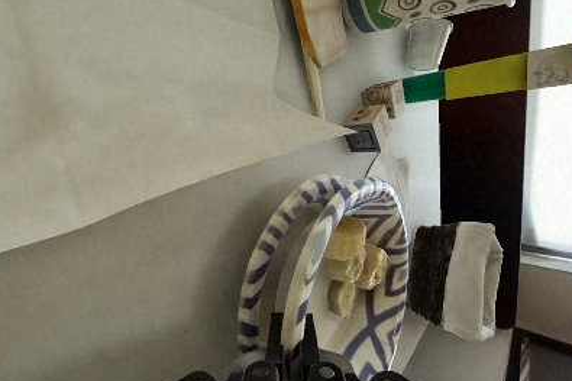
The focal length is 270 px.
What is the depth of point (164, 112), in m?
0.121
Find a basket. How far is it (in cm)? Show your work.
Position in the image: (440, 261)
Edges: (448, 331), (460, 221)
Size in pixels = √((460 - 448)² + (331 - 221)²) = 111 px
Physical size ≈ 13.6 cm
Depth = focal length · physical size / size in pixels = 270 · 13.6 / 111 = 33.1 cm
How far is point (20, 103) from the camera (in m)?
0.094
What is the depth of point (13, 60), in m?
0.094
